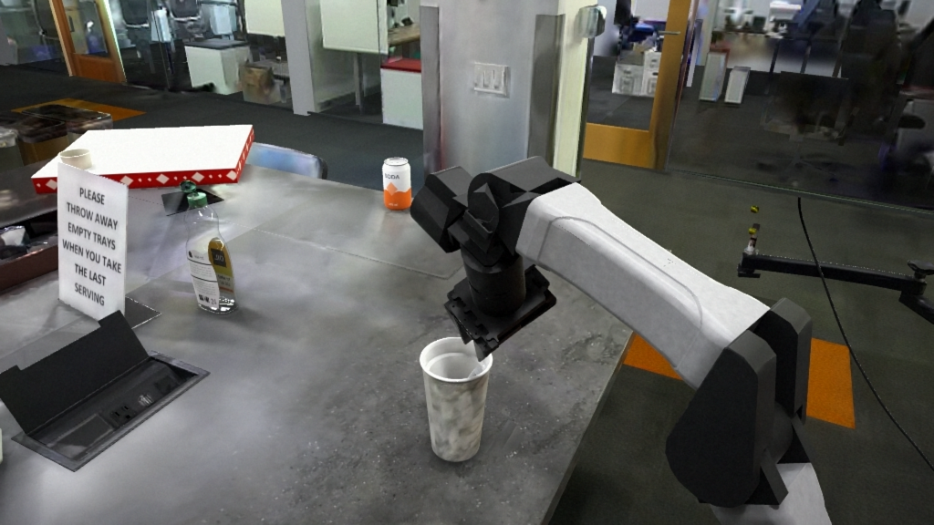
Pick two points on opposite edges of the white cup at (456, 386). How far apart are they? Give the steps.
True span ≈ 16.4 cm
Opposite edges: (456, 337), (456, 462)
Span in the image = 462 - 337 = 125 px
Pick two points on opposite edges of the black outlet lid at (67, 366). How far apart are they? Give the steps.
True span ≈ 7.9 cm
Opposite edges: (57, 350), (86, 395)
Span in the image = √((86 - 57)² + (395 - 350)²) = 54 px
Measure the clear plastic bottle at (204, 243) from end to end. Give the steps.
True span ≈ 24.1 cm
Opposite edges: (189, 181), (222, 313)
Span in the image = √((222 - 189)² + (313 - 181)²) = 136 px
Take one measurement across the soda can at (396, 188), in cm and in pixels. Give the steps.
True span ≈ 13.3 cm
Opposite edges: (395, 157), (398, 210)
Span in the image = √((398 - 395)² + (210 - 157)²) = 53 px
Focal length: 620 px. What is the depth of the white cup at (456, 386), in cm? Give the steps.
Depth = focal length · true span / span in the image = 620 · 16.4 / 125 = 81.3 cm
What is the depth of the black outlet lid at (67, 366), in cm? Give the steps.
Depth = focal length · true span / span in the image = 620 · 7.9 / 54 = 90.7 cm
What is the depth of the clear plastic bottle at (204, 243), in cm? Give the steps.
Depth = focal length · true span / span in the image = 620 · 24.1 / 136 = 109.9 cm
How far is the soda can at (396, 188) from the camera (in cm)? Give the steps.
Depth = focal length · true span / span in the image = 620 · 13.3 / 53 = 155.6 cm
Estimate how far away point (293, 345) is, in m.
1.04
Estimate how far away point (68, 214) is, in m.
1.10
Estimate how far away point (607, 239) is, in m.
0.46
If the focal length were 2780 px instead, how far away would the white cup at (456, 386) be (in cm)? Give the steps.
Depth = focal length · true span / span in the image = 2780 · 16.4 / 125 = 364.7 cm
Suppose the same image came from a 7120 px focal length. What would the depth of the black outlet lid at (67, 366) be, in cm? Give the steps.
Depth = focal length · true span / span in the image = 7120 · 7.9 / 54 = 1041.6 cm
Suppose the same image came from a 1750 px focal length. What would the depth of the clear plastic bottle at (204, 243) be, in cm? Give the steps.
Depth = focal length · true span / span in the image = 1750 · 24.1 / 136 = 310.1 cm
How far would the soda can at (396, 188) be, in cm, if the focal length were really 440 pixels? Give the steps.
Depth = focal length · true span / span in the image = 440 · 13.3 / 53 = 110.4 cm
